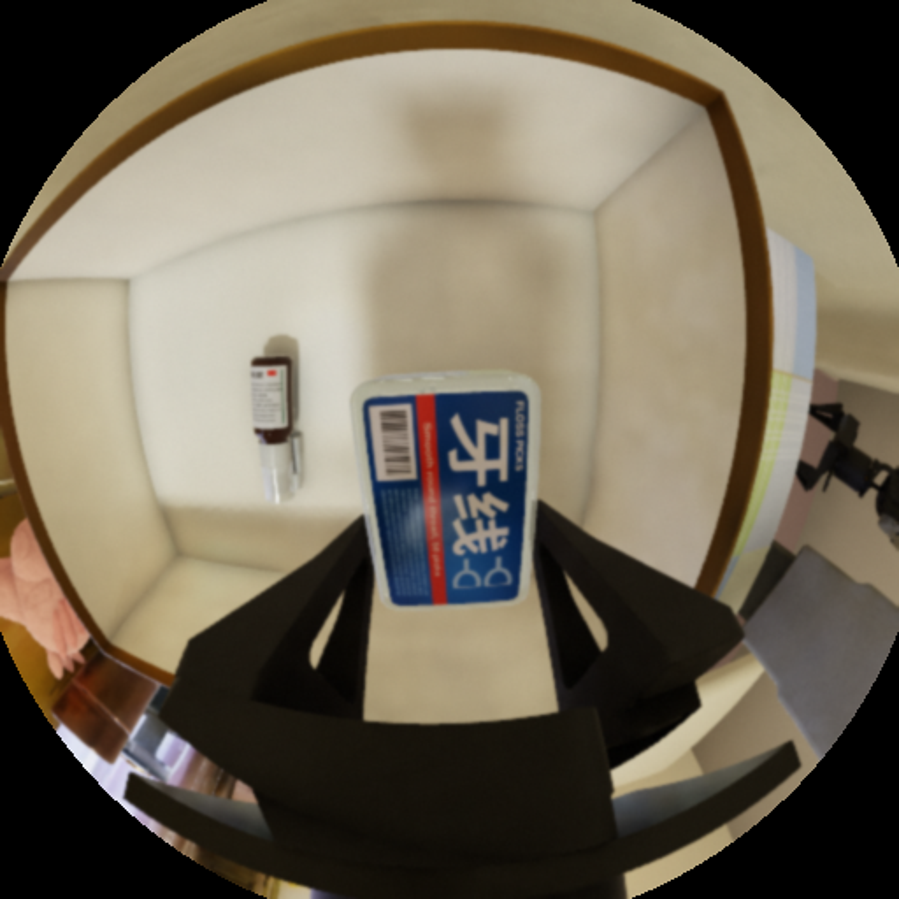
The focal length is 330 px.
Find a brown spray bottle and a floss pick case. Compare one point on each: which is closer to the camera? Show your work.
Brown spray bottle: pixel (278, 452), depth ≈ 17.2 cm
Floss pick case: pixel (450, 524), depth ≈ 10.3 cm
Depths: 10.3 < 17.2
Answer: floss pick case
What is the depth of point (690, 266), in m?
0.087
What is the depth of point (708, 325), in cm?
8.5
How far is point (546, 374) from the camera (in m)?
0.183
